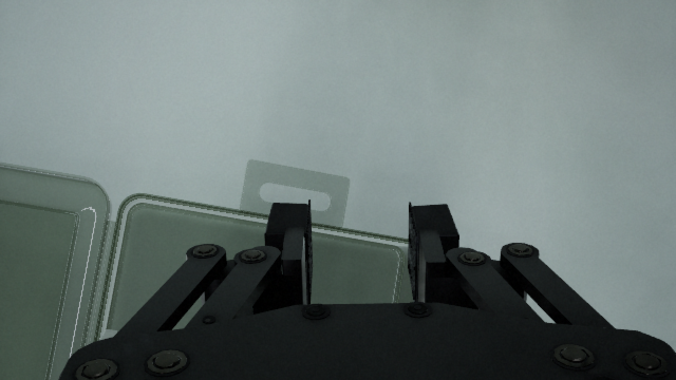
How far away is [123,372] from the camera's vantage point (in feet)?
0.381

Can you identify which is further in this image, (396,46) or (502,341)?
(396,46)

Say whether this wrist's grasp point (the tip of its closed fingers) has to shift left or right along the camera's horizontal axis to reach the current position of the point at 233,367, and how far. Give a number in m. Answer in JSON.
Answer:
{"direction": "left", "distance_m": 0.020}

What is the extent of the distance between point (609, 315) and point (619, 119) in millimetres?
85

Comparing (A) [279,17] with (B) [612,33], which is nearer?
(A) [279,17]

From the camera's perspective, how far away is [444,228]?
0.547 ft

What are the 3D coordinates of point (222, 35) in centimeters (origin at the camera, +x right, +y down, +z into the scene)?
(-4.5, -6.0, 31.1)

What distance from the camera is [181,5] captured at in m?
0.308

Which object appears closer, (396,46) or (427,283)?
(427,283)

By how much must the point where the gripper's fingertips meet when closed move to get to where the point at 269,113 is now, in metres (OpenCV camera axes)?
(-0.032, -0.039, 0.127)

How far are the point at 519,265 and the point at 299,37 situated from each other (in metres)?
0.189

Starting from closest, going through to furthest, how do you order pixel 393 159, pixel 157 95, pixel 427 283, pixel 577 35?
pixel 427 283
pixel 157 95
pixel 393 159
pixel 577 35

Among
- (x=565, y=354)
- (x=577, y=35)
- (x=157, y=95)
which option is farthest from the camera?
(x=577, y=35)

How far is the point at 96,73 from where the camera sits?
299 mm

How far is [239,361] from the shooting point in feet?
0.387

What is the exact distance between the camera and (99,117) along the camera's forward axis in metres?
0.299

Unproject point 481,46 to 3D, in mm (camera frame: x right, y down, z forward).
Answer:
(60, -60, 336)

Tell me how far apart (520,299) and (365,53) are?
19.9 centimetres

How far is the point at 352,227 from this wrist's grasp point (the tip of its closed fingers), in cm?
13.3

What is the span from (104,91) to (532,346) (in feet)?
0.730

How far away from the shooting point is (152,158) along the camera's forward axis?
0.994 feet

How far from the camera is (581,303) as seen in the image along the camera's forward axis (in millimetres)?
139

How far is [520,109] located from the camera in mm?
339

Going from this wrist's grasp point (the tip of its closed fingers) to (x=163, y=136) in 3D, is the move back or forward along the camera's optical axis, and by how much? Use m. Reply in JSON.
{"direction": "forward", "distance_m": 0.118}

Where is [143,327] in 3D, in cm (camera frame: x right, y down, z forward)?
(-3.2, 2.3, 13.2)

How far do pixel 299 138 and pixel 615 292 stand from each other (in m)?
0.152

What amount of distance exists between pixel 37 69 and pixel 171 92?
0.160 feet
